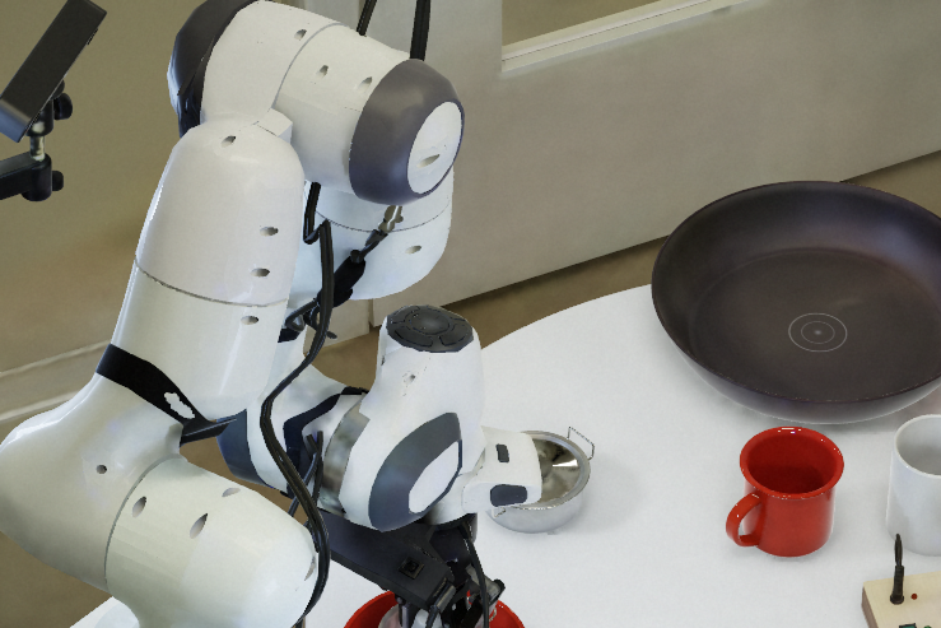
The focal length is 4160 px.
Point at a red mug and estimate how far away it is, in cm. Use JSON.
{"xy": [791, 474], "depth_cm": 368.3}
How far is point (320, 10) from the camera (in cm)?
460.4
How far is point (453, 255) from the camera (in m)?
4.943
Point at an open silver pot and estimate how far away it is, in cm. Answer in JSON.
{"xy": [572, 507], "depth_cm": 366.0}
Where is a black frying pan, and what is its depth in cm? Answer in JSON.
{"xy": [891, 314], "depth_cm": 388.4}
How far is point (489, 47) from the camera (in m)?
4.758
